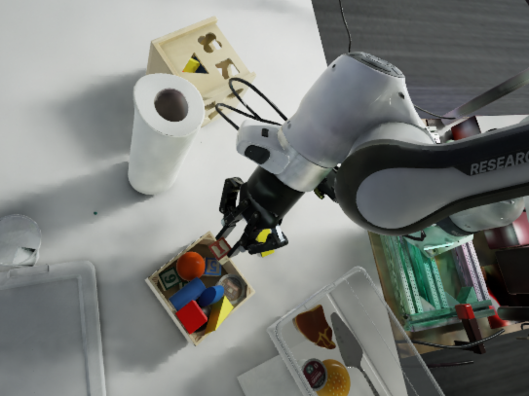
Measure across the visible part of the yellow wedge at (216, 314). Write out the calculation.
Physical span ≈ 5.5 cm
Edge pixels: (206, 327), (227, 300)
Span in the image = √((227 - 206)² + (327 - 300)²) = 34 px
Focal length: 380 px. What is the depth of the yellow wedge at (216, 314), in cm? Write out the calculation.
Depth = focal length × physical span / span in the image = 380 × 5.5 / 34 = 61.5 cm
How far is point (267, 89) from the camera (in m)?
0.865
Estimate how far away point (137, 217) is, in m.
0.703
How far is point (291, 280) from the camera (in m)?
0.743
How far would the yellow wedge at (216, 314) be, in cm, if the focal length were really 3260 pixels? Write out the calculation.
Depth = focal length × physical span / span in the image = 3260 × 5.5 / 34 = 527.4 cm
